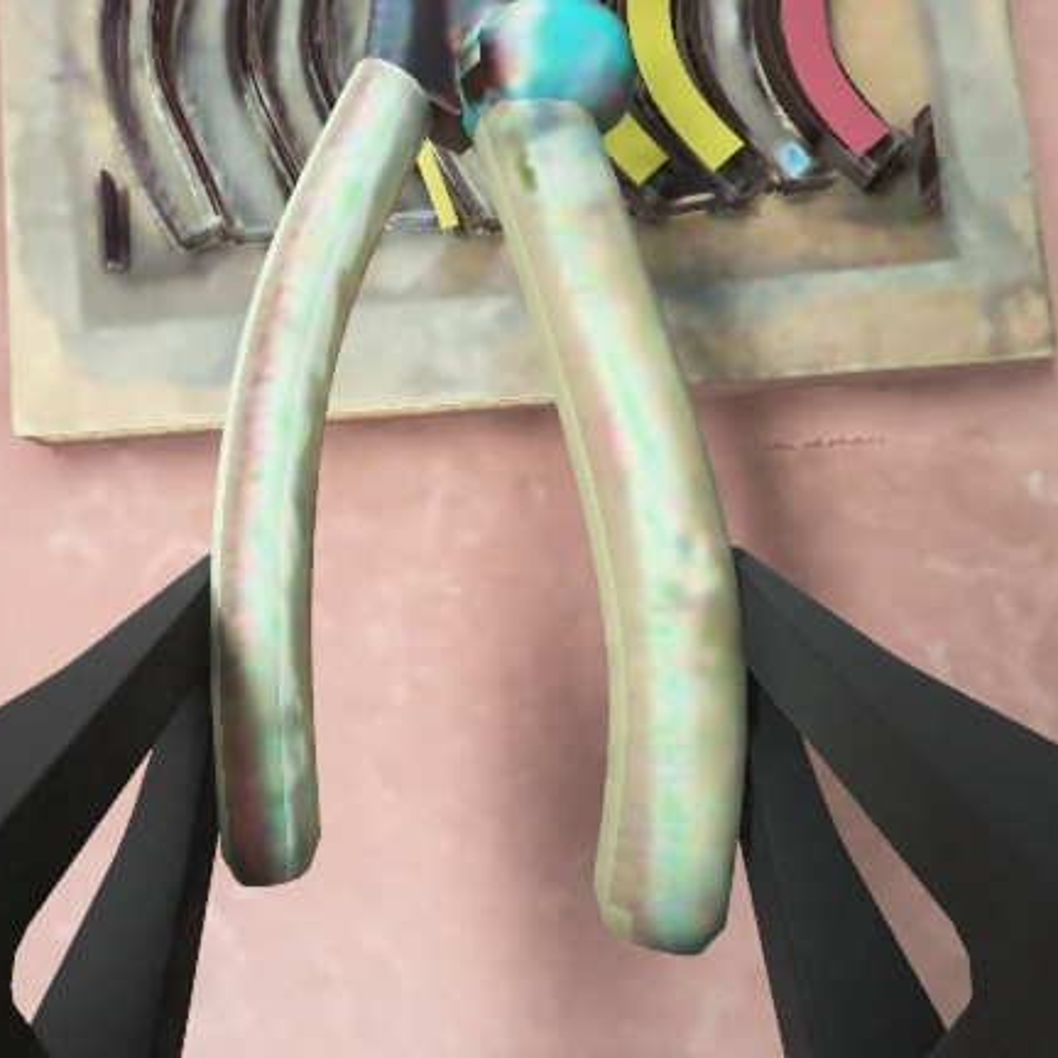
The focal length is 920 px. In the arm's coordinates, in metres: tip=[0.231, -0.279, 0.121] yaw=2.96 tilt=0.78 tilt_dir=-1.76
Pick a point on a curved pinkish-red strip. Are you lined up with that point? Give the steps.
Curved pinkish-red strip: at (814, 74)
Going straight down, the gripper lands at: (464, 598)
Offset right in the image ≈ 0.076 m
Offset up in the image ≈ 0.111 m
Image right, in the arm's axes = (cos(yaw), sin(yaw)) = (cos(2.96), sin(2.96)) = (-0.984, 0.181)
Image up, in the arm's axes = (-sin(yaw), cos(yaw)) = (-0.181, -0.984)
Move = offset right × image right + offset up × image up = 0.076 × (-0.984, 0.181) + 0.111 × (-0.181, -0.984) = (-0.095, -0.095) m
New position = tip + move = (0.231, -0.279) + (-0.095, -0.095) = (0.136, -0.374) m
Distance to move = √((-0.095)² + (-0.095)²) = 0.134 m
Lined up (within 0.02 m)? 0.134 ≥ 0.02, so no
